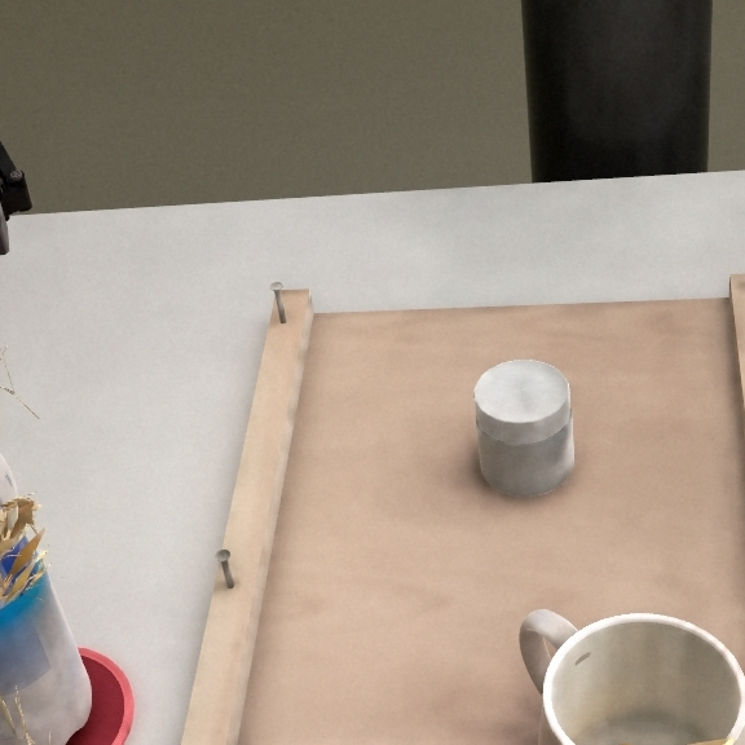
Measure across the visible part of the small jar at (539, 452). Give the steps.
Actual size: about 5.0 cm
Edges: (480, 460), (574, 449)
Size in pixels = sqrt((574 - 480)^2 + (460 - 449)^2) = 95 px
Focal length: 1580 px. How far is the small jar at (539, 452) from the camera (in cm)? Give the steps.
Depth = focal length * actual size / size in pixels = 1580 * 5.0 / 95 = 83.2 cm
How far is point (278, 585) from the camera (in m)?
0.810
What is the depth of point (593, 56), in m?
1.042
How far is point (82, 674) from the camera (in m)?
0.744
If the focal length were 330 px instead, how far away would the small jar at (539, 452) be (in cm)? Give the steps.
Depth = focal length * actual size / size in pixels = 330 * 5.0 / 95 = 17.4 cm
